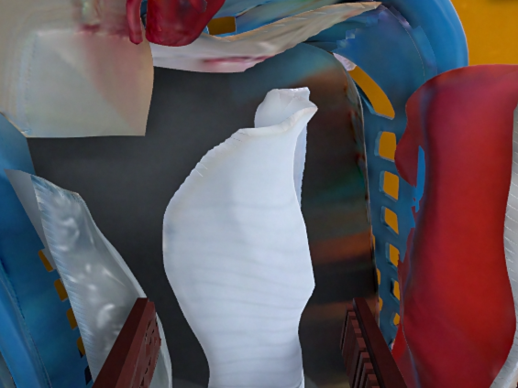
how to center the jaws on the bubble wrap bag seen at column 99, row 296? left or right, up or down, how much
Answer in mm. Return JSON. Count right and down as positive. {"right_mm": -56, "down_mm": -6}
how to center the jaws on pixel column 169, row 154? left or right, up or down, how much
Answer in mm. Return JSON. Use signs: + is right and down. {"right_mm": -38, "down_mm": -40}
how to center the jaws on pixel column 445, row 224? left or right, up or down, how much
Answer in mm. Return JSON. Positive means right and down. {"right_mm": 69, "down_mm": -32}
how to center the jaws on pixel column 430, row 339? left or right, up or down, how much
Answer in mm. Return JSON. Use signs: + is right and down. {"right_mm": 75, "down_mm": 21}
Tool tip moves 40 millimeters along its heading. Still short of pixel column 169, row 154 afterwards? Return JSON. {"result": true}
